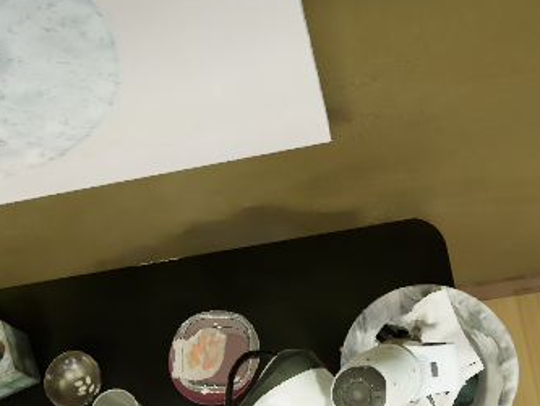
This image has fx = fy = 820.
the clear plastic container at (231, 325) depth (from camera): 1.66 m
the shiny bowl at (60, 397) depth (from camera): 1.69 m
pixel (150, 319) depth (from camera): 1.74 m
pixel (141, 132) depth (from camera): 1.15 m
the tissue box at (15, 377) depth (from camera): 1.65 m
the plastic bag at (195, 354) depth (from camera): 1.62 m
